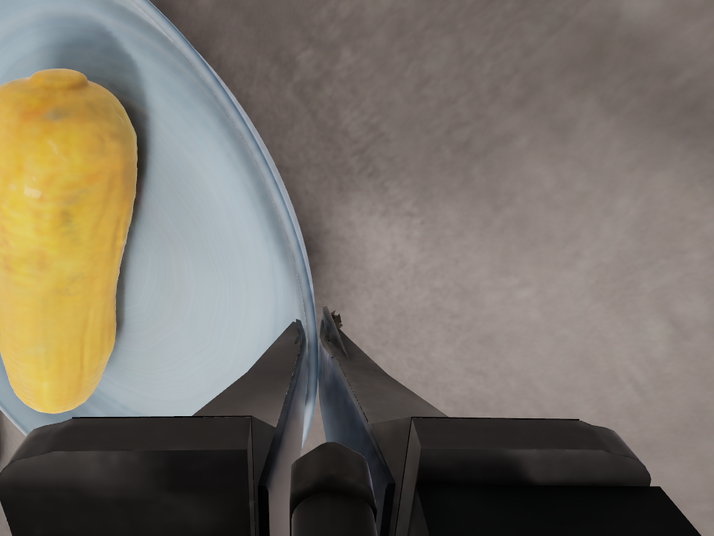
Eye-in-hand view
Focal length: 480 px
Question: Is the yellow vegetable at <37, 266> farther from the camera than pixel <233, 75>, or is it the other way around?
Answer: Pixel <233, 75>

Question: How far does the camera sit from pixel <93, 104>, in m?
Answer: 0.120 metres

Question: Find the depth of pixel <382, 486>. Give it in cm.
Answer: 6.8 centimetres

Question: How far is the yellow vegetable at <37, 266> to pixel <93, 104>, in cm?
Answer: 4.9 centimetres

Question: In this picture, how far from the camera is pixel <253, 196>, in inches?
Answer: 5.3 inches

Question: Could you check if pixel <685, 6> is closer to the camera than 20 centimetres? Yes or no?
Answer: Yes

